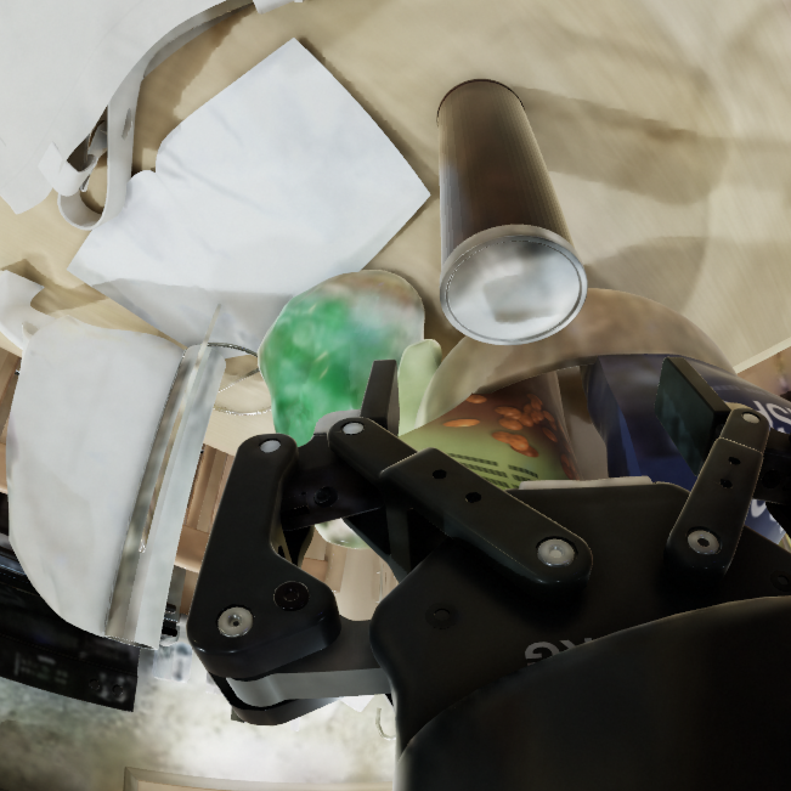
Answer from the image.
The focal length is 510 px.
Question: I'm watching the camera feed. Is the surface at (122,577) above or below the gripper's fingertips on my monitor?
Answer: below

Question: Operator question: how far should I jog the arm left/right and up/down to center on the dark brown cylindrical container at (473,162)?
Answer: 1.6 cm to the left, then 6.3 cm up

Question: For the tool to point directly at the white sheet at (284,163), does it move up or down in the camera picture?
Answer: up

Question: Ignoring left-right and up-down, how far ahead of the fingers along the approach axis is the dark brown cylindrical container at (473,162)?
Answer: 7.4 cm

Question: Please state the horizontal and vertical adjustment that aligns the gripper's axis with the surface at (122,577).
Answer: 26.1 cm to the left, then 19.7 cm down

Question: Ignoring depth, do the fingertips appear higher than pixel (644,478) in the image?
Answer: yes

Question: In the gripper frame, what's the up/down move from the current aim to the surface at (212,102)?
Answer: 10.7 cm up

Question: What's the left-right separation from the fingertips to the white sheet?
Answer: 13.3 cm to the left

